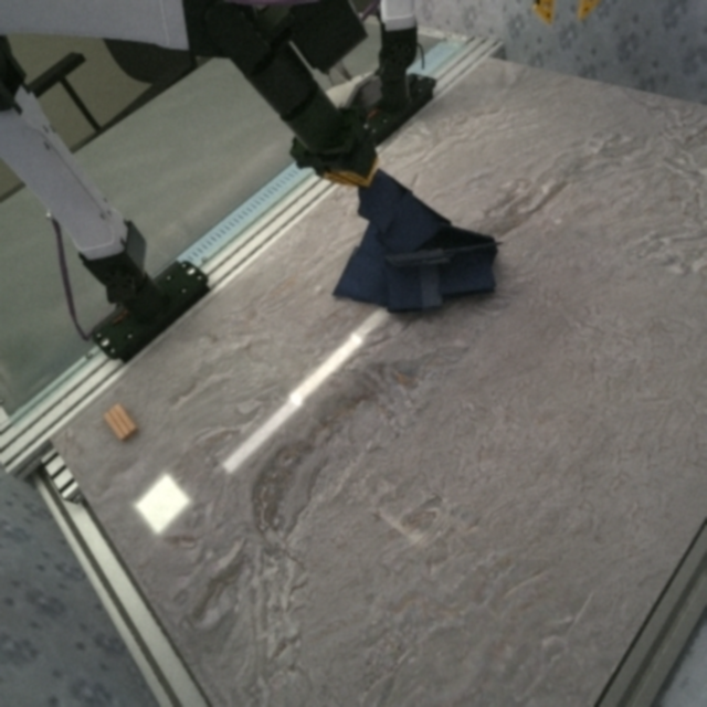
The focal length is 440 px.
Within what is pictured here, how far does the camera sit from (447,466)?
52.3 centimetres

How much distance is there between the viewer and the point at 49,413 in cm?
68.7

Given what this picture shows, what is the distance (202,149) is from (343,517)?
0.852 meters

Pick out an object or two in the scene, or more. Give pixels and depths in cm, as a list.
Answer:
- wooden strips [127,431]: 62.5 cm
- dark blue cloth [402,276]: 63.0 cm

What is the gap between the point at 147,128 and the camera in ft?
3.531

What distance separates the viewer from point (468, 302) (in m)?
0.637

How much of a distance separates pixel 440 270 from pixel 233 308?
13.13 inches

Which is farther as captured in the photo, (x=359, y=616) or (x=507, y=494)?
(x=507, y=494)

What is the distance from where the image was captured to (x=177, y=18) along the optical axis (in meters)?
0.390

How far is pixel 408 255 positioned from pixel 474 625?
443 mm

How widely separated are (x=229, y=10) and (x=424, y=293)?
38.0cm

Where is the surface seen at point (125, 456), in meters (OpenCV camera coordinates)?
(-0.318, 0.144, 0.618)

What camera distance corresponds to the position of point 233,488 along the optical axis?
0.562 meters

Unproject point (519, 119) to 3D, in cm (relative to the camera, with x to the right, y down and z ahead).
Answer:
(30.8, -43.3, 82.1)

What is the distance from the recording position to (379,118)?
0.865 metres

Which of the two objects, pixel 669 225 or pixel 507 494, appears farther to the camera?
pixel 669 225

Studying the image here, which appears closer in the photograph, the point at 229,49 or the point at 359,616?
the point at 229,49

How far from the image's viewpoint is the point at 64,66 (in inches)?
63.56
